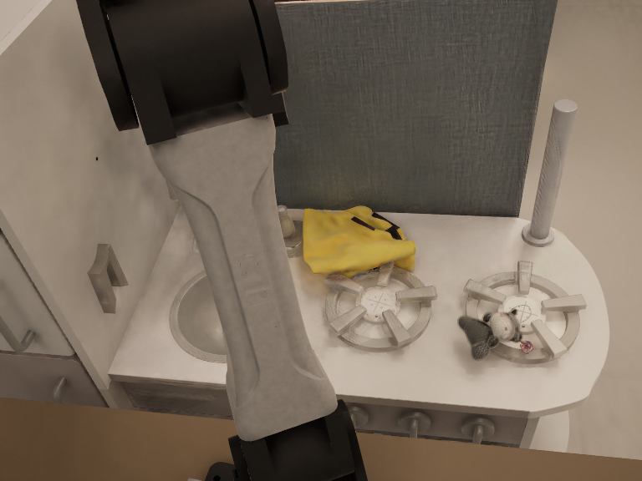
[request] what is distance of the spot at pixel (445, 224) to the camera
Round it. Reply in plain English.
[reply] Estimated at 0.88 m.
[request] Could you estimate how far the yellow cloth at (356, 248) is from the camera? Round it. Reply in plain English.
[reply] Its depth is about 0.81 m.
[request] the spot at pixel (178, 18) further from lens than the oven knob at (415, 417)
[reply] nope
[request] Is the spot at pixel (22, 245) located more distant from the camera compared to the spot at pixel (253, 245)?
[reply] yep
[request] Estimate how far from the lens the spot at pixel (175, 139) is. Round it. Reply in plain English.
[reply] The camera is 0.32 m from the spot at pixel (175, 139).
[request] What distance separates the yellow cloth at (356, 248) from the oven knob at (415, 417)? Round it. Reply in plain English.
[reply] approx 0.22 m
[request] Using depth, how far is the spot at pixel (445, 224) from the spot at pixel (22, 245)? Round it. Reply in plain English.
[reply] About 0.53 m apart.
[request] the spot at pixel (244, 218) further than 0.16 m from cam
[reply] yep
